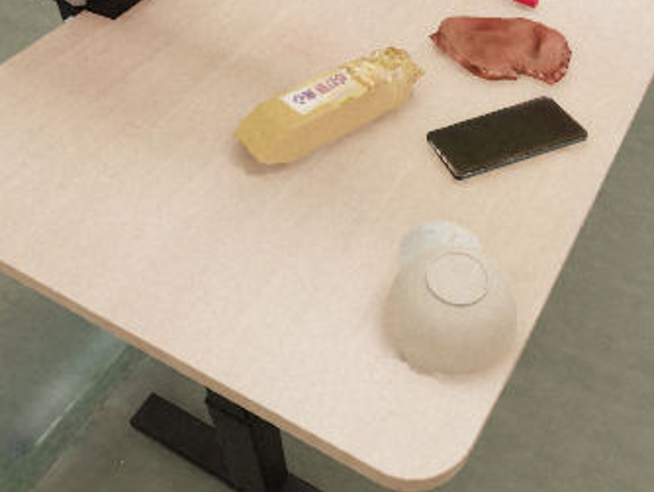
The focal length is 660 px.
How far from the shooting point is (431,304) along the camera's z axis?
53.1cm

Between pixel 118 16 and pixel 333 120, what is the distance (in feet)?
1.266

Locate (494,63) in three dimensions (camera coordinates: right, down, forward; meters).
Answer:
(0.203, -0.220, 0.783)

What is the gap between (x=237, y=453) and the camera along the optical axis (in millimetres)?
1064

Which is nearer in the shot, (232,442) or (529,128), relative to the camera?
(529,128)

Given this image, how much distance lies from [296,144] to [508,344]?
295 millimetres

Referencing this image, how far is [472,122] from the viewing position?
0.727 meters

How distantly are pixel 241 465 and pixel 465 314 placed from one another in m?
0.694

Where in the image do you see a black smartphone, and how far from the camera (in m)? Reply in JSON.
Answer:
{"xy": [541, 122], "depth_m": 0.724}

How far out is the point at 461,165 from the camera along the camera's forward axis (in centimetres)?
68.7

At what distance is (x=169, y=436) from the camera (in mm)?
1276

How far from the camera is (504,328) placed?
0.538 m

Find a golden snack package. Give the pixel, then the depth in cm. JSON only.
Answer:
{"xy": [331, 106], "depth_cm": 69.2}

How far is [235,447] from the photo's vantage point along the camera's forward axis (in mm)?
1045

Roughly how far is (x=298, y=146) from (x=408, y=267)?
0.679 ft

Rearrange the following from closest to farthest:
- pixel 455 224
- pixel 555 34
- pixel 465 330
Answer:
pixel 465 330
pixel 455 224
pixel 555 34

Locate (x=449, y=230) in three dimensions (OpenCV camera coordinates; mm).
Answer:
(119, -16, 642)

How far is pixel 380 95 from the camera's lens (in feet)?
2.369

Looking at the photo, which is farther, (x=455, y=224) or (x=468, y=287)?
(x=455, y=224)
